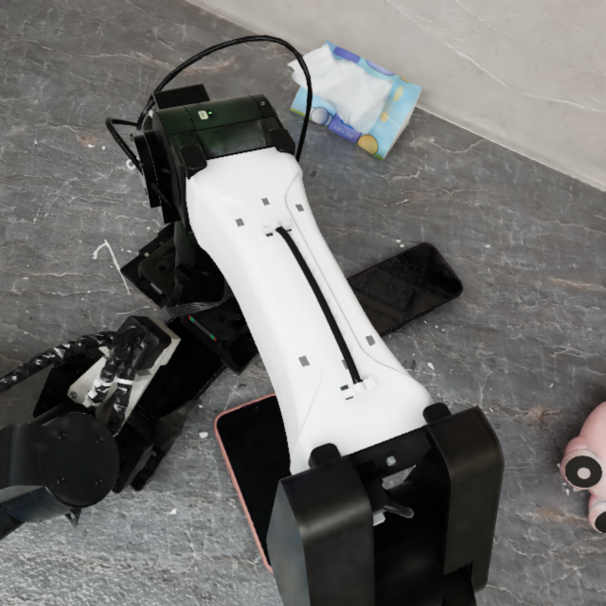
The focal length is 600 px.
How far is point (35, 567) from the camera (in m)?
0.491
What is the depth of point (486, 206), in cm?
73.7
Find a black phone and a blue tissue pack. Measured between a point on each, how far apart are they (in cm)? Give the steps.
Black phone: pixel (393, 282), depth ≈ 65.4 cm
Blue tissue pack: pixel (382, 112), depth ≈ 70.5 cm
Offset in the image plane ≈ 20.4 cm
Depth offset = 70.5 - 65.4 = 5.1 cm
Straight-line distance = √(offset in the image plane² + depth offset²) = √(20.4² + 5.1²) = 21.0 cm
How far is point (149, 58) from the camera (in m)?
0.751
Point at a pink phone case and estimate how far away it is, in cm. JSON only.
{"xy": [254, 531], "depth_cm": 52.1}
